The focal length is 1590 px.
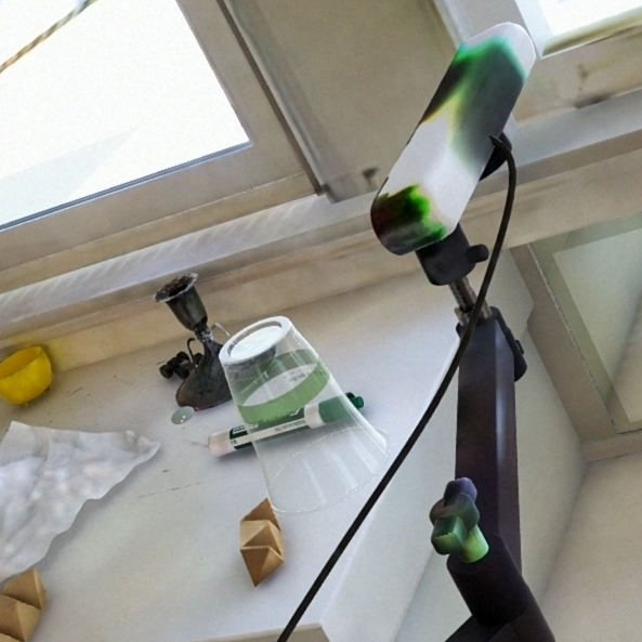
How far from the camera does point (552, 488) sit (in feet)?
4.199

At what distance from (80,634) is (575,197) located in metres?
0.496

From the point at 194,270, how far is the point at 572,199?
0.328 m

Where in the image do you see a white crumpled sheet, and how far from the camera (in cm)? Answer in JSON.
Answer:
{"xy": [66, 470], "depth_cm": 126.9}

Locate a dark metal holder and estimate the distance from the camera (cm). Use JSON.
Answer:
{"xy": [202, 394], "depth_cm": 126.6}

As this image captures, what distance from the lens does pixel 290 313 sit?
1.353 meters

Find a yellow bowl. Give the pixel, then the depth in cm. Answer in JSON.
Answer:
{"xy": [9, 381], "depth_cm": 144.0}

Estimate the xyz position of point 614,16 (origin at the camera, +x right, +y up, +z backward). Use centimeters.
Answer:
(22.4, 23.2, -121.4)

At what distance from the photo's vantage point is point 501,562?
60.7cm

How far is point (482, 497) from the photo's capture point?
0.649 m

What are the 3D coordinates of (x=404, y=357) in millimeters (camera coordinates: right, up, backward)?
(62, -27, -1173)

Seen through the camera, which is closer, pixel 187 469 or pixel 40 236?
pixel 187 469

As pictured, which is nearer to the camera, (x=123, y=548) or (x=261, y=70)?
(x=123, y=548)

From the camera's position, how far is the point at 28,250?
4.950 feet

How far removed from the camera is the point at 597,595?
1.189 metres

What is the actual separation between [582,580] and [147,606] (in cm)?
36.3

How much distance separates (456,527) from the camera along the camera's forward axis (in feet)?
1.945

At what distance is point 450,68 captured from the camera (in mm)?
803

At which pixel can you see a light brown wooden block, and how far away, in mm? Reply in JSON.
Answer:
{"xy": [14, 631], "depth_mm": 1061}

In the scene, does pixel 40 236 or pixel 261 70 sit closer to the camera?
pixel 261 70

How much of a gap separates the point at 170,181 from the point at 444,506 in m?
0.845

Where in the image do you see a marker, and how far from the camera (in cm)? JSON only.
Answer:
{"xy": [239, 435], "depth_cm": 115.3}
